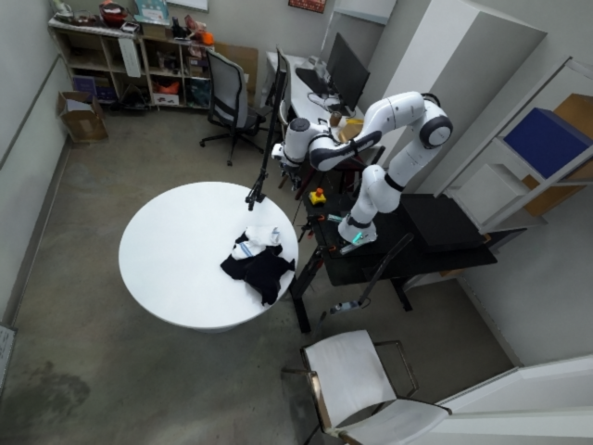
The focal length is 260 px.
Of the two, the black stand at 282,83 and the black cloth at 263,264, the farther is the black cloth.
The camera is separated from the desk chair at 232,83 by 2.29 m.
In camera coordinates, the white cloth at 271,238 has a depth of 1.37 m.
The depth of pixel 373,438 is 1.01 m.
